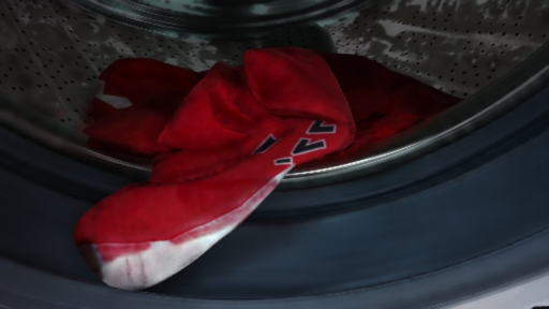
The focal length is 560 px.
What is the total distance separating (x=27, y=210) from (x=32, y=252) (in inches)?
0.75

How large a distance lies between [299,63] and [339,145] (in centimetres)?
5.7

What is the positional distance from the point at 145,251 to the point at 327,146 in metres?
0.09

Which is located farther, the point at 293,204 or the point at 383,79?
the point at 383,79

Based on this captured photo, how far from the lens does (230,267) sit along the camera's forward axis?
0.26 meters

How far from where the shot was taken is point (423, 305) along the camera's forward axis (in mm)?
249

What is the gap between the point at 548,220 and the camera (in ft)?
0.77

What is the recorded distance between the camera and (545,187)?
24.3 centimetres

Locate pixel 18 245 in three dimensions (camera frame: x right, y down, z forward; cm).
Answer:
(-9.8, 3.5, 21.7)

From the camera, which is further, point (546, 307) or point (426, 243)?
point (426, 243)

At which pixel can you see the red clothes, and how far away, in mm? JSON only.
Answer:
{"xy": [201, 153], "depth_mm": 250}

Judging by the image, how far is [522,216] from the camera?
244 mm

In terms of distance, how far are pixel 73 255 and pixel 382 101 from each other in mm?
229

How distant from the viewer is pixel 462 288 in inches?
9.64

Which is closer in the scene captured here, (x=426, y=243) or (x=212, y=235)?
(x=212, y=235)

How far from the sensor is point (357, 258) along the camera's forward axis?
0.27m

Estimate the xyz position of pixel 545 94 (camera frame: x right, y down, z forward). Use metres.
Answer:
(0.130, -0.028, 0.270)

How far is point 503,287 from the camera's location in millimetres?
245
